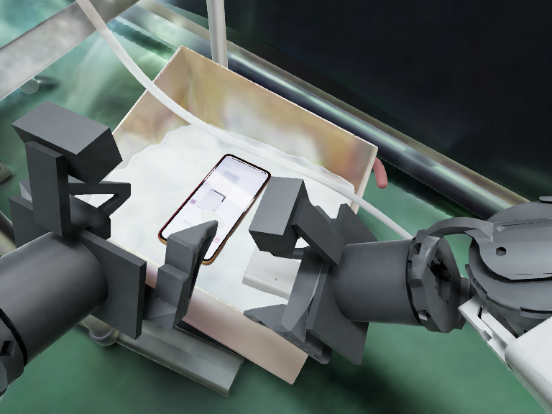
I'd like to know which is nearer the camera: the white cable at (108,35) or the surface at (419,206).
the white cable at (108,35)
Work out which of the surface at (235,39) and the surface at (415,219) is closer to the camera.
the surface at (415,219)
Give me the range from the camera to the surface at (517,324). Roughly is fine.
~18 cm
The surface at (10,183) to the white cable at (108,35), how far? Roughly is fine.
~61 cm
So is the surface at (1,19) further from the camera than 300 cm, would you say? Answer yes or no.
no
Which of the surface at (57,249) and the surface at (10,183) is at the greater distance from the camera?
the surface at (10,183)
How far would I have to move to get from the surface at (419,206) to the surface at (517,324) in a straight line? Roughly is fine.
~59 cm
